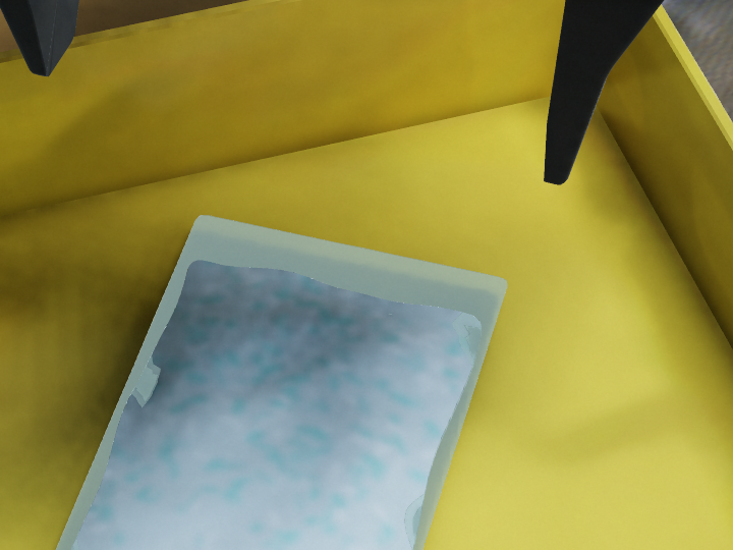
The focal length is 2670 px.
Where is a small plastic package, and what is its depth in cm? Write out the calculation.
Position in the image: (333, 444)
Edges: (122, 394), (439, 496)
Span in the image = √((439 − 122)² + (496 − 394)²) = 333 px
Physical span ≈ 6.6 cm
Distance from the camera = focal length × physical span / span in the image = 2670 × 6.6 / 333 = 52.9 cm
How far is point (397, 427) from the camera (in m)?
0.513
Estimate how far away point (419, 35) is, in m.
0.553
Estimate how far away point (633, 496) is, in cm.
51.1
